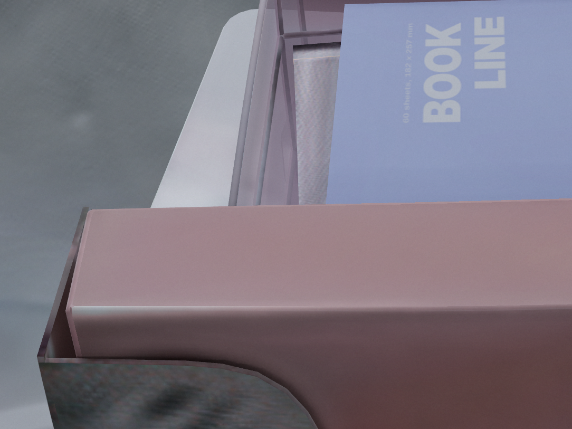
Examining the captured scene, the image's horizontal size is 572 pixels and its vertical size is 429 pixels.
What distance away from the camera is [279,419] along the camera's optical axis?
0.638 metres

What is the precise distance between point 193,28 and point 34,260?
1.774 feet

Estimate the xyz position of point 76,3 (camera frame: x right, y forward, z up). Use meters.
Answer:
(-0.325, 2.741, 0.327)

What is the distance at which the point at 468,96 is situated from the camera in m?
0.810

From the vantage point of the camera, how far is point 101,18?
106.47 inches

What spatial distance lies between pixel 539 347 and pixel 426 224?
0.203 ft

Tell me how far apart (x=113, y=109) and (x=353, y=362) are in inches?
75.78

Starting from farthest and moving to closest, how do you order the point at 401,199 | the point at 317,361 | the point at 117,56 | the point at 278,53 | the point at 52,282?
the point at 117,56, the point at 52,282, the point at 278,53, the point at 401,199, the point at 317,361

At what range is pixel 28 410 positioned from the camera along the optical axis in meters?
2.080

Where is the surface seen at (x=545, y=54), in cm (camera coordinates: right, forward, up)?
(12.2, 83.0, 7.6)

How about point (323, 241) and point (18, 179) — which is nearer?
point (323, 241)

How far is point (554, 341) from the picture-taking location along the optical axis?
613mm

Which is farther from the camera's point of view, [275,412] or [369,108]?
[369,108]

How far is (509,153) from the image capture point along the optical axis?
0.776 metres

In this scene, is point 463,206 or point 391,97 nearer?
point 463,206

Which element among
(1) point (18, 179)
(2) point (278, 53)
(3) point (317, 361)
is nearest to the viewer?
(3) point (317, 361)

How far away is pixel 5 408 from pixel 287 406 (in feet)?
4.920

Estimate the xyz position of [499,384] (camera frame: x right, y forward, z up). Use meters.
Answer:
(0.076, 0.628, -0.061)

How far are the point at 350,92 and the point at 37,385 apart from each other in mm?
1356

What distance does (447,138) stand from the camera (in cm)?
78.8

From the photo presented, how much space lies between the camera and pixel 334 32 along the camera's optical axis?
91.1cm

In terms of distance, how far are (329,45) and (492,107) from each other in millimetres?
111

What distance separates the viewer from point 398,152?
78.3cm
